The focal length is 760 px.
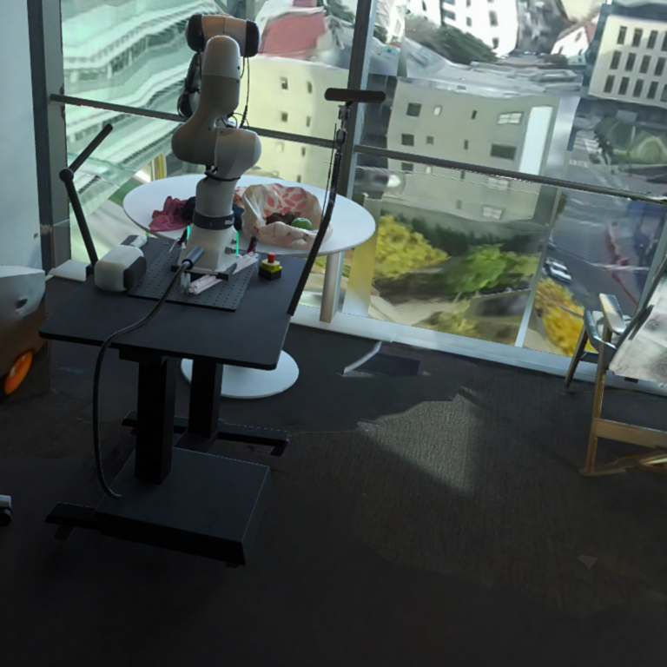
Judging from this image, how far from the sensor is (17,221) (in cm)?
362.3

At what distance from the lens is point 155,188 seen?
3.163m

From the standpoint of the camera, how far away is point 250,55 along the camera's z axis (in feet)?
7.283

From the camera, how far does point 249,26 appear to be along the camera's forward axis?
7.149ft

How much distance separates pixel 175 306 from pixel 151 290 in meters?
0.103

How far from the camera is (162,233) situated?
269.4cm

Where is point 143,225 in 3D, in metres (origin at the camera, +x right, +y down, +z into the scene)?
(-0.684, -0.390, 2.743)

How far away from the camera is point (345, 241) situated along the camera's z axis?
9.358 ft

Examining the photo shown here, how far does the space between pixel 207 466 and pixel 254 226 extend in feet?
2.797

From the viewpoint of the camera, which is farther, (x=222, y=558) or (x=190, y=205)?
(x=190, y=205)

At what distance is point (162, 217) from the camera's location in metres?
2.777

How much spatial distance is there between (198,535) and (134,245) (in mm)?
920

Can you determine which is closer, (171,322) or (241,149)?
(171,322)

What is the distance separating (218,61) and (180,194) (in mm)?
1089

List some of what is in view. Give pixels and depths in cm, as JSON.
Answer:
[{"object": "stop button", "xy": [271, 266], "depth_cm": 232.0}, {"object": "pink cloth", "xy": [165, 221], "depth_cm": 276.0}, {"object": "white rounded box", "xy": [121, 263], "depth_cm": 210.6}]

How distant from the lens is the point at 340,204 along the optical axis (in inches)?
128.70

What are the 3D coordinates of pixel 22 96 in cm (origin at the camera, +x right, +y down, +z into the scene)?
(-141.8, -107.8, 346.3)

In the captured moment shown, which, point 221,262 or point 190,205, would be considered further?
point 190,205
